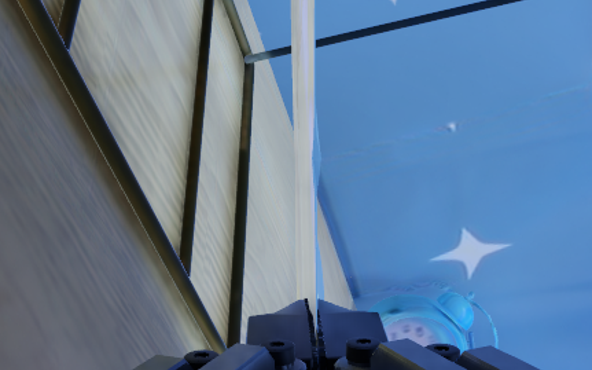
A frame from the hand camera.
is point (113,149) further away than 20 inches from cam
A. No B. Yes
A
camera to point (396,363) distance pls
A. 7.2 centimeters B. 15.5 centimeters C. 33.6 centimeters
B
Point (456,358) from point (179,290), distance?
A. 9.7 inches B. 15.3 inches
A
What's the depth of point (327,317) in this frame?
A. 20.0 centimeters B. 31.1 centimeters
A
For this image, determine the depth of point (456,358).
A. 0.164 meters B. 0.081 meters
A
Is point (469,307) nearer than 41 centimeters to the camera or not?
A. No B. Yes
A
